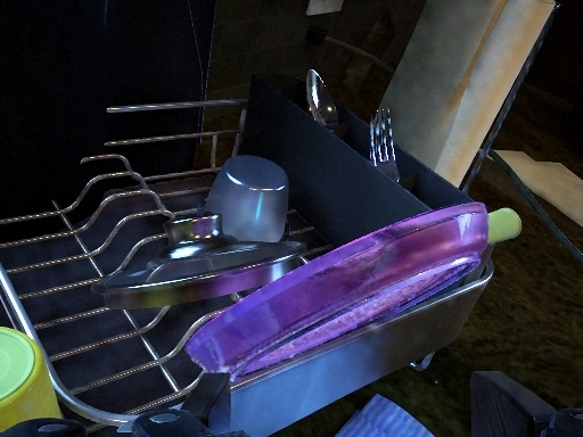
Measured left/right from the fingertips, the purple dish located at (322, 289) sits 0.002m left.
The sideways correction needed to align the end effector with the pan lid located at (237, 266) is 0.049m left.
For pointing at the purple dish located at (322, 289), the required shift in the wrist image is up.
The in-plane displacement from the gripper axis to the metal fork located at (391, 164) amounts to 0.071m right and 0.100m up.
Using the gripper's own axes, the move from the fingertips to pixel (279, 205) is 0.026m left, 0.065m up and 0.371m forward.
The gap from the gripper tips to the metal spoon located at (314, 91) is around 0.448m.
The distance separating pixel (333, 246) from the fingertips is 0.416m.
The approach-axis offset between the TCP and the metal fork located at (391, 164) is 0.358m.
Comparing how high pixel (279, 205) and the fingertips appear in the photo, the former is higher.
